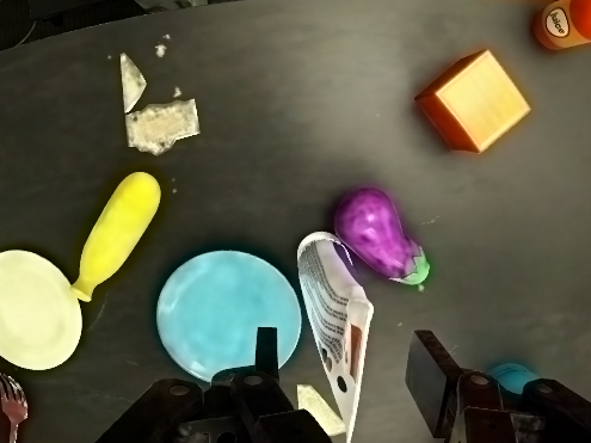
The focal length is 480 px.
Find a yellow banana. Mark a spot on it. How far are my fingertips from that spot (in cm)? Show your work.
Where the fingertips would meet: pixel (342, 352), depth ≈ 17.1 cm
Yellow banana: pixel (100, 253), depth ≈ 29.8 cm
Forward = object depth - fingertip depth = 29.8 - 17.1 = 12.7 cm
Right of the fingertips ≈ -13.2 cm
Down from the fingertips ≈ -4.1 cm
Straight-line distance = sqrt(forward^2 + right^2 + down^2) = sqrt(12.7^2 + (-13.2)^2 + (-4.1)^2) = 18.8 cm
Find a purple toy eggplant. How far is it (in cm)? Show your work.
Pixel: (367, 237)
Opposite edges: (358, 255), (401, 227)
Span in pixels = sqrt((401 - 358)^2 + (255 - 227)^2) = 51 px
Physical span ≈ 3.2 cm
Depth = focal length * physical span / span in pixels = 480 * 3.2 / 51 = 30.1 cm
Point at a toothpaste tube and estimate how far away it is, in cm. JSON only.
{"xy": [336, 309], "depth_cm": 19.1}
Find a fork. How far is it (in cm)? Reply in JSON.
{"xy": [17, 408], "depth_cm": 36.8}
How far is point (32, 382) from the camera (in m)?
0.362
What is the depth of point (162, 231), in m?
0.324
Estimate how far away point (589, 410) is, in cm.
10.2
